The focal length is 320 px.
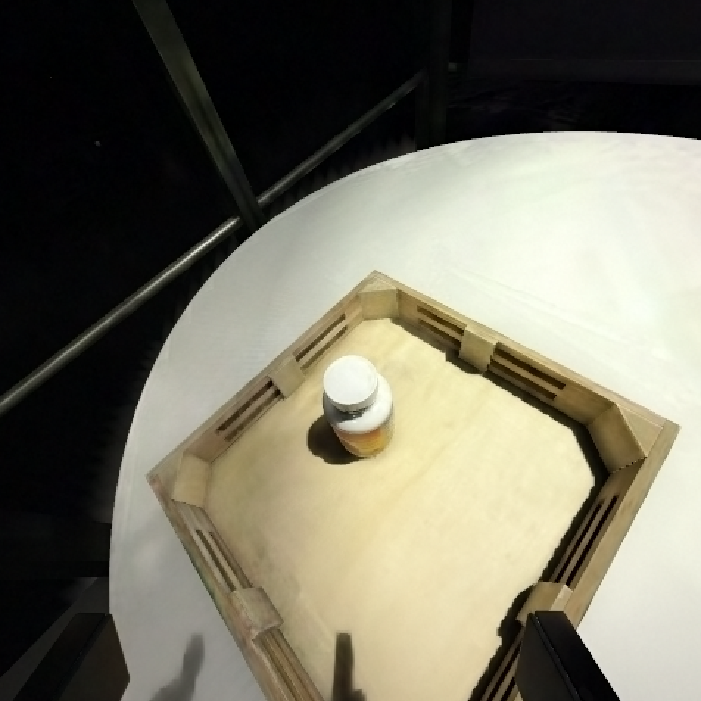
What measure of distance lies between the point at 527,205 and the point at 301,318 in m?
0.354

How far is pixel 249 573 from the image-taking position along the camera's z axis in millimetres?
262

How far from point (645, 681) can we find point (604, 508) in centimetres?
9.5

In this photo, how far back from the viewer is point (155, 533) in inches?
11.54

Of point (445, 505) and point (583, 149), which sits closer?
point (445, 505)

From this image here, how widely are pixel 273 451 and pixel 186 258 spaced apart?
0.659 meters

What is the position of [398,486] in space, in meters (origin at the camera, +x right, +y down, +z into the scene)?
(0.041, 0.117, 0.281)

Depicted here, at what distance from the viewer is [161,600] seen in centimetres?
26.4

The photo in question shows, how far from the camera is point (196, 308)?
0.452m

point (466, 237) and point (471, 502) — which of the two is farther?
point (466, 237)

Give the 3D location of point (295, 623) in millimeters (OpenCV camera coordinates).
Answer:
(-42, 202, 241)

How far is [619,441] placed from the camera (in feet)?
0.804

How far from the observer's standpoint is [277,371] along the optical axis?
30.8cm

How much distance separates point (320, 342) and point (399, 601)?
9.02 inches

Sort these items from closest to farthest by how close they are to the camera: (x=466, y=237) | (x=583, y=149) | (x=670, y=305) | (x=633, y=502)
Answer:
(x=633, y=502) → (x=670, y=305) → (x=466, y=237) → (x=583, y=149)

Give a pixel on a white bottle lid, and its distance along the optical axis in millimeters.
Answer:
(351,388), 225 millimeters

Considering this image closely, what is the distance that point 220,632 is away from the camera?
0.809ft

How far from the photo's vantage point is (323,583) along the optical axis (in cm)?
25.1
